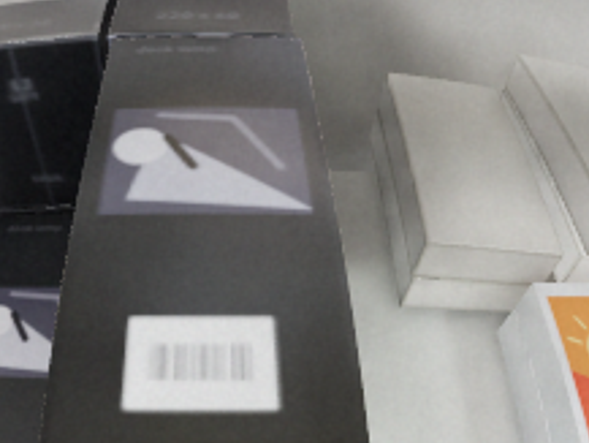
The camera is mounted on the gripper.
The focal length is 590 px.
Given the surface at (210, 175) and the surface at (194, 311), the farther one from the lens is the surface at (210, 175).
Judging by eye, the surface at (245, 281) is 0.145 metres from the camera.
Of the surface at (63, 99) and the surface at (9, 441), the lower depth value goes to the surface at (9, 441).
The depth of the surface at (4, 395) is 0.215 metres.
